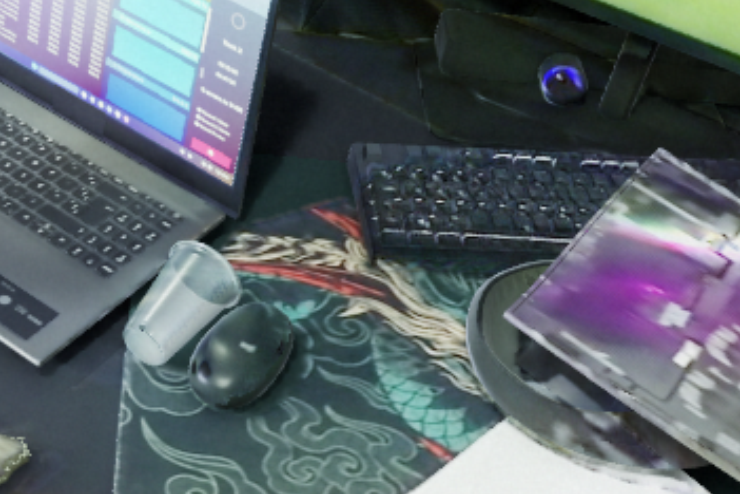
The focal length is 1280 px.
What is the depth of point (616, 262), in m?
1.008
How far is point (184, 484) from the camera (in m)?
0.909
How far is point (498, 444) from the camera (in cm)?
97.2
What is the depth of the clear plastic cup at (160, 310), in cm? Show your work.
Real span ≈ 10.0 cm
Opposite edges: (124, 340), (225, 258)
Span in the image = √((225 - 124)² + (340 - 258)²) = 130 px
Depth = focal length · real span / span in the image = 1280 · 10.0 / 130 = 98.5 cm
